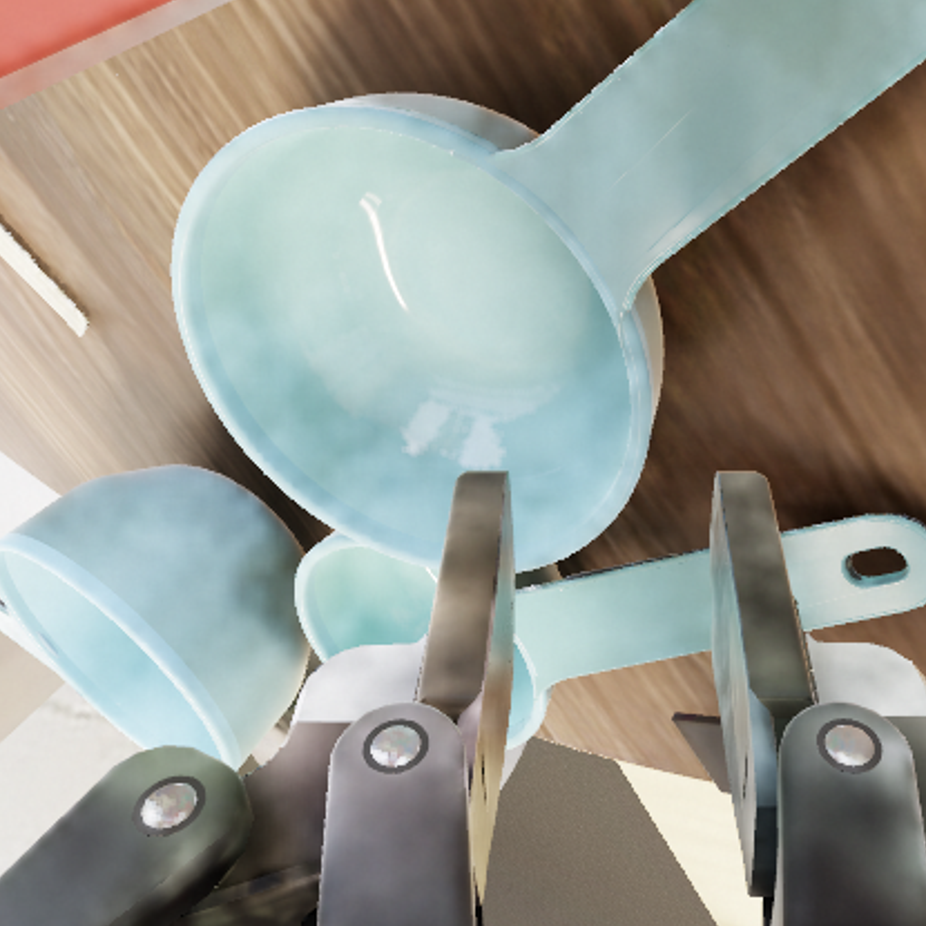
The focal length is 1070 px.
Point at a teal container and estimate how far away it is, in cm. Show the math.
Location: (137, 599)
Edges: (53, 500), (291, 700)
Size in the image = √((291 − 53)² + (700 − 500)²) = 311 px
Physical size ≈ 8.2 cm
Distance from the camera = focal length × physical size / size in the image = 1070 × 8.2 / 311 = 28.2 cm
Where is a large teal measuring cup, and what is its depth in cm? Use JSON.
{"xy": [487, 338], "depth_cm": 19.9}
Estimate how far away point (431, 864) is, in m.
0.085
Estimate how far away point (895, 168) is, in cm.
14.6
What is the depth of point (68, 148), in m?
0.258
